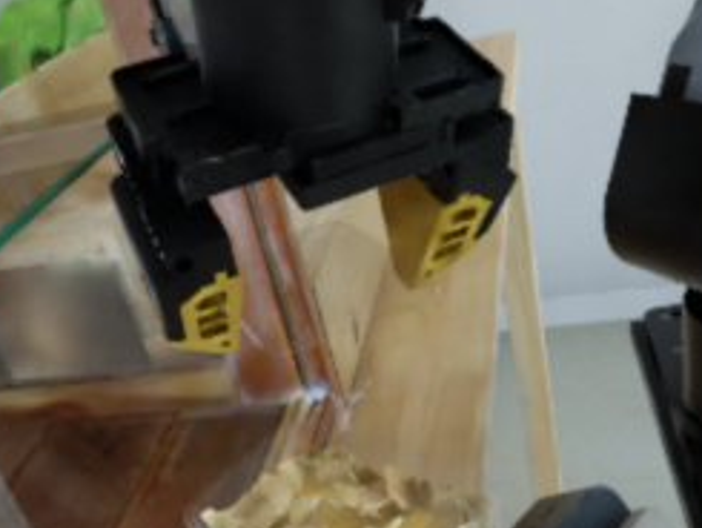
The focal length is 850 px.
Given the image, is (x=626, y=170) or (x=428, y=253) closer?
(x=428, y=253)

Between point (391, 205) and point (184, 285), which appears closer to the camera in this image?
point (184, 285)

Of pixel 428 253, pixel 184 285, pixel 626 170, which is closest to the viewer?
pixel 184 285

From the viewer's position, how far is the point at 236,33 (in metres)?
0.224

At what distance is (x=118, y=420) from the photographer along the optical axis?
0.511 meters

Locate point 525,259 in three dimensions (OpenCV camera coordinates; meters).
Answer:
(0.258, -0.001, 1.307)

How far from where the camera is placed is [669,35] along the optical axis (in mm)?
2039

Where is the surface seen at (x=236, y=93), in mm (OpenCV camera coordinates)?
(-32, -45, 237)

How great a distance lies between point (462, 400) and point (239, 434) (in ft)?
0.423

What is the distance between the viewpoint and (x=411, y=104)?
0.806 ft

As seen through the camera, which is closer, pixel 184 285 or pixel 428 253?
pixel 184 285

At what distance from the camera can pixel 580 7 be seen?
204.2cm

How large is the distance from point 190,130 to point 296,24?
4.8 cm

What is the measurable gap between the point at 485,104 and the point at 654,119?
9.4cm

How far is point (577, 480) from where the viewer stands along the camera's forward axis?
1.828 meters

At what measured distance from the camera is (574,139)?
2.176 m

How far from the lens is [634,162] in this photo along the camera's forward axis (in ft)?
1.091

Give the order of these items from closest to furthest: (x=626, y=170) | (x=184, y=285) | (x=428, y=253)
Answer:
(x=184, y=285) < (x=428, y=253) < (x=626, y=170)

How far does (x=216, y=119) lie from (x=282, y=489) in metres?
0.131

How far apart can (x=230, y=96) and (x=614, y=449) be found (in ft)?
5.992

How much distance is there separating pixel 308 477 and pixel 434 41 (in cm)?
15.3

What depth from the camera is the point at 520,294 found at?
4.380ft

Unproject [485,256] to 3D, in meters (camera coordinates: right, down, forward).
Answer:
(0.097, -0.003, 0.639)
